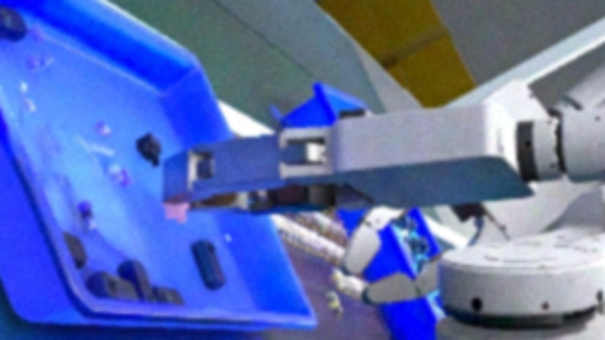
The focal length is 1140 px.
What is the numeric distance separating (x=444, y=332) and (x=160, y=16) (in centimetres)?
81.6

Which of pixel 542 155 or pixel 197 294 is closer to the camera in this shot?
pixel 542 155

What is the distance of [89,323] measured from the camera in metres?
0.746

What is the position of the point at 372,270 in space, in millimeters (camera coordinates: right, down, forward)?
(92, 132, 1496)

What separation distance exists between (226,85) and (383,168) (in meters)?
0.624

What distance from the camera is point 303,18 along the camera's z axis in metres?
2.195

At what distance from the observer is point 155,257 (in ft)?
2.977

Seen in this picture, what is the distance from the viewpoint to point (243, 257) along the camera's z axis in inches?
42.12

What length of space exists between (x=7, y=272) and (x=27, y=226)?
2.9cm

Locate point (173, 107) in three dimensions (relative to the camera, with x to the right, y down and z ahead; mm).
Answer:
(-123, -61, 1115)

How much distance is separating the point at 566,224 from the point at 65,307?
0.955 feet

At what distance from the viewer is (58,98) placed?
0.892 m

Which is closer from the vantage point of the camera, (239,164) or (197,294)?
(239,164)

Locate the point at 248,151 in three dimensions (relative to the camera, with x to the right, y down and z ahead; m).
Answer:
(-0.039, -0.014, 0.854)

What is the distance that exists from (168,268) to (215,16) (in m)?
0.676

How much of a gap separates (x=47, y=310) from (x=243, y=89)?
823 mm

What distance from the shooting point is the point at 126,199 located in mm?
913

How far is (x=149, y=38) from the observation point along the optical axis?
3.383 feet

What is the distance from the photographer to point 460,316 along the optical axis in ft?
1.752

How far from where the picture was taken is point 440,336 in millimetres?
547
